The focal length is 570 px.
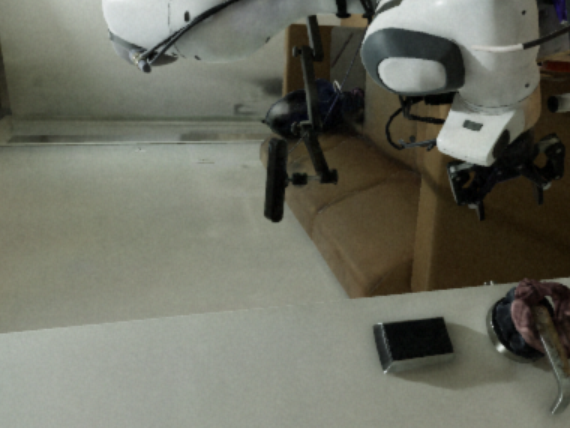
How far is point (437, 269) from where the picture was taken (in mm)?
1629

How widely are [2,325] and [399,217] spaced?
4.094 ft

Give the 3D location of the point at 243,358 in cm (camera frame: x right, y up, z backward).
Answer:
(-4.7, -16.9, -70.6)

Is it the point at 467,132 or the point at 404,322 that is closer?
the point at 467,132

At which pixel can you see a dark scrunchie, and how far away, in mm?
(504, 317), 742 mm

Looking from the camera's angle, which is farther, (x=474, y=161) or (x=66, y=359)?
(x=66, y=359)

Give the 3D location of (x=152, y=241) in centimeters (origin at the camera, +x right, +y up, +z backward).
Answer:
(-50.8, -10.0, -230.7)

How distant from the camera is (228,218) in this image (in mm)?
2552

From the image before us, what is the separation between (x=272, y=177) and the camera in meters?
1.155

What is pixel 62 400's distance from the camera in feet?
2.147

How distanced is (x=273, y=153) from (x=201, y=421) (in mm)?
593

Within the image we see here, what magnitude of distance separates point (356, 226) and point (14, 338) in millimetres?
1424

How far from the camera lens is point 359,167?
8.069 feet

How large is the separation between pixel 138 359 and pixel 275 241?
165.1 cm

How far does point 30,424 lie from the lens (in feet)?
2.093

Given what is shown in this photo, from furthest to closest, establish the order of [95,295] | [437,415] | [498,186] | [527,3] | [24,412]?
[95,295], [498,186], [437,415], [24,412], [527,3]

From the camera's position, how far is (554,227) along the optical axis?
65.72 inches

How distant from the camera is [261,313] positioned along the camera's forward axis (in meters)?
0.740
